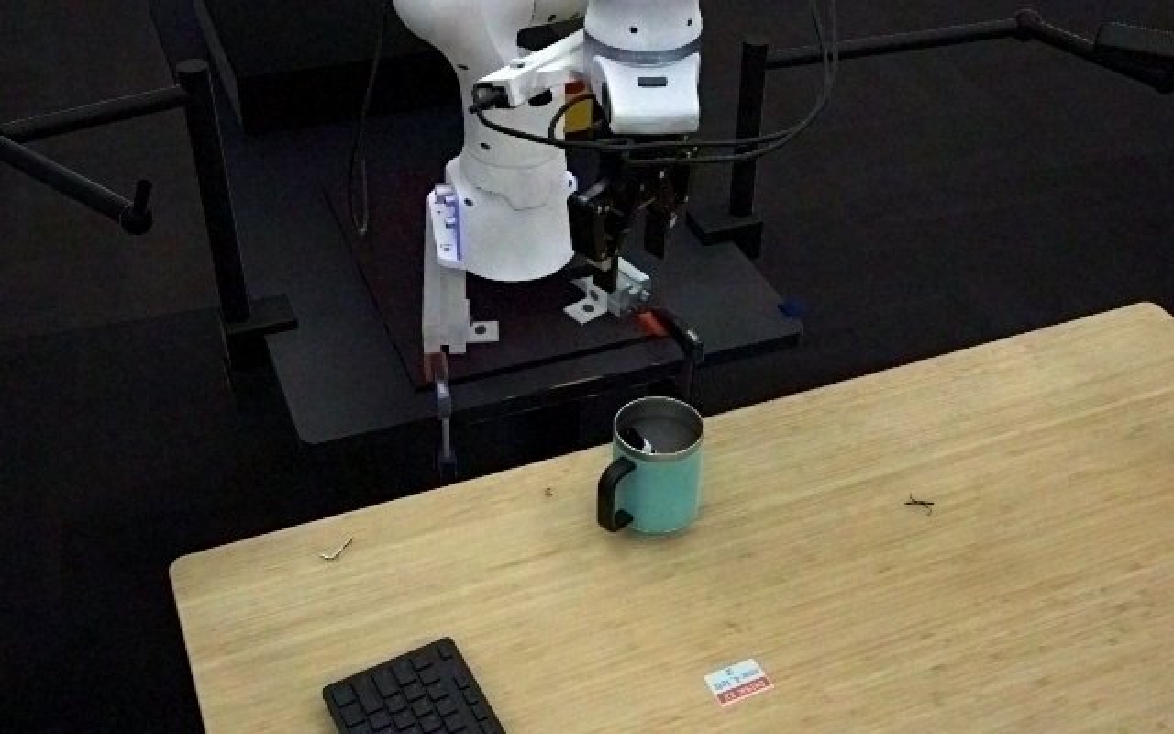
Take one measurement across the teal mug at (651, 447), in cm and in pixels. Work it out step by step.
Real size ~ 13.9 cm
Endpoints: (644, 533), (656, 396)
Size in the image = sqrt((656 - 644)**2 + (533 - 396)**2) = 138 px
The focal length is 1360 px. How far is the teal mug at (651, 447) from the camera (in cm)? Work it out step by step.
Distance = focal length * real size / size in the image = 1360 * 13.9 / 138 = 137.0 cm
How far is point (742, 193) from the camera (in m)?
1.732
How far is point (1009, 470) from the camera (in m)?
1.463
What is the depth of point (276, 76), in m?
1.879
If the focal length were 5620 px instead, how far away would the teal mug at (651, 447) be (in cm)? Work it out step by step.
Distance = focal length * real size / size in the image = 5620 * 13.9 / 138 = 566.1 cm
